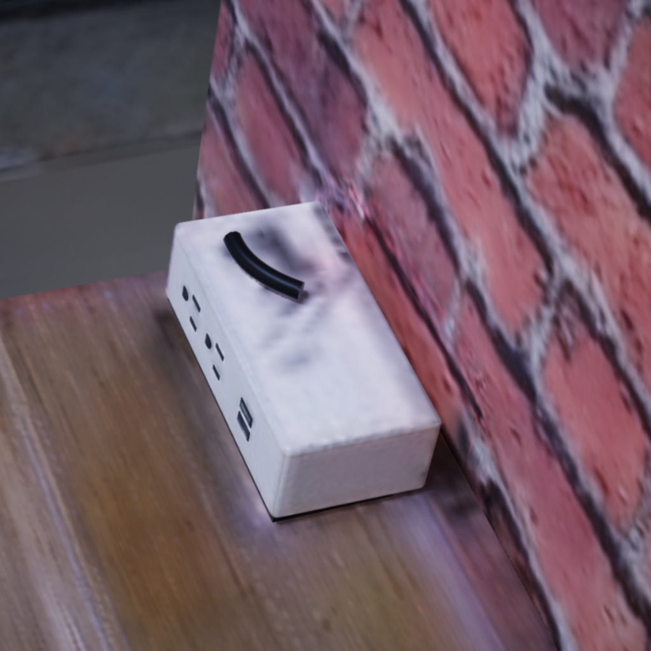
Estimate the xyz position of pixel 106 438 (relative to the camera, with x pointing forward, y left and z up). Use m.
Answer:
(1.062, 0.094, -0.048)

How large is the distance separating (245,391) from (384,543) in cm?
8.7

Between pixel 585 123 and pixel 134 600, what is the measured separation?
0.885ft

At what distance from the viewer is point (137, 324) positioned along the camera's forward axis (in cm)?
111.1

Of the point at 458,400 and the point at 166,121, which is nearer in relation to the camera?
the point at 458,400

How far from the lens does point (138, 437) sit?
106.5cm

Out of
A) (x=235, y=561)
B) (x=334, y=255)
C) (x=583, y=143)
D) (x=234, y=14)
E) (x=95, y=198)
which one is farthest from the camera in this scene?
(x=95, y=198)

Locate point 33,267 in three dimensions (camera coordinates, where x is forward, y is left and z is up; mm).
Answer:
(2347, 276, 55)

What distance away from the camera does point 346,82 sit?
3.713 ft

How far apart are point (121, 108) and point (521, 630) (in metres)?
1.566

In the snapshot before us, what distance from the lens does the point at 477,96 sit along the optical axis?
3.283ft

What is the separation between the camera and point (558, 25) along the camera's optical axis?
91.5 cm

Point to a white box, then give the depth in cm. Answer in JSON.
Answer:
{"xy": [295, 290], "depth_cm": 106.2}

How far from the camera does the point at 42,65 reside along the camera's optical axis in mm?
2549

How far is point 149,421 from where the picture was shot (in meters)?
1.072

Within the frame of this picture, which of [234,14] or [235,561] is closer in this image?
[235,561]

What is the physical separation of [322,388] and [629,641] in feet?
0.572

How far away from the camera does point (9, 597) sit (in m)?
0.997
